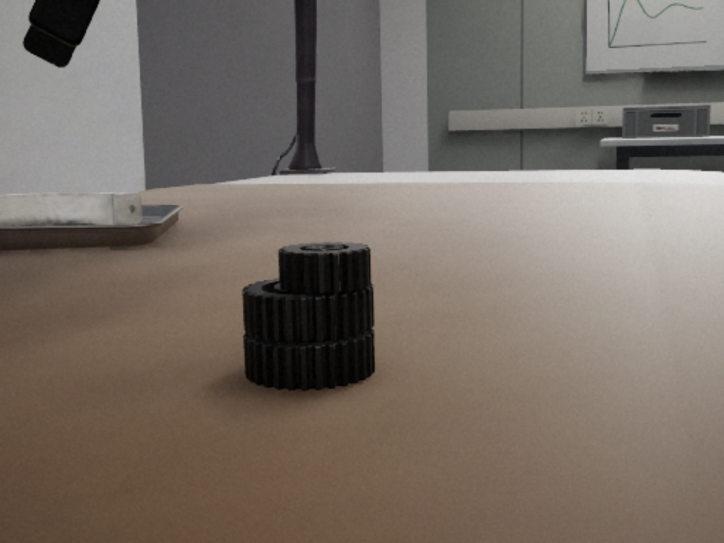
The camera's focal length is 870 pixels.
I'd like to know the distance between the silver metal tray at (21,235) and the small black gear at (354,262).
Approximately 326 mm

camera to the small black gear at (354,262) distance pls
Approximately 204 mm

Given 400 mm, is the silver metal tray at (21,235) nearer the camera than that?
No

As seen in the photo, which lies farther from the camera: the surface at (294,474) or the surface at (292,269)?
The surface at (292,269)

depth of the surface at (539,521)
Approximately 132 mm

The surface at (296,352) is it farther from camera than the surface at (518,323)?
No

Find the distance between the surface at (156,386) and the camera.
Approximately 209 mm

